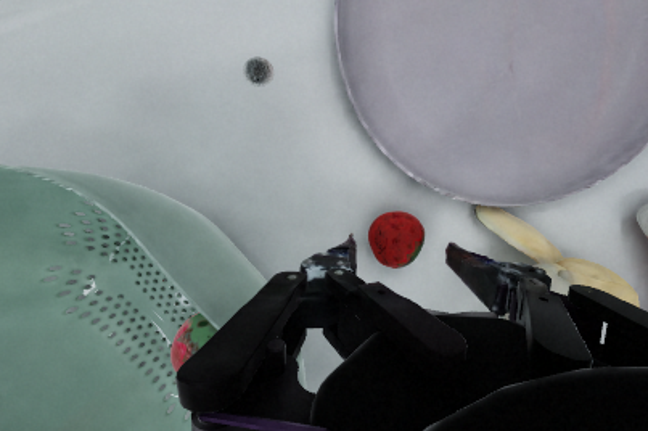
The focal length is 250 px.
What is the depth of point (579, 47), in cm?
19.2
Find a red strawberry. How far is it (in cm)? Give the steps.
Location: (396, 245)
Endpoints: (396, 210), (396, 268)
Size in pixels = 268 - 210 = 58 px
Actual size ≈ 4.4 cm
Depth = focal length * actual size / size in pixels = 250 * 4.4 / 58 = 19.0 cm
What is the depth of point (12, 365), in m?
0.17
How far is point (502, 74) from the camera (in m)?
0.20
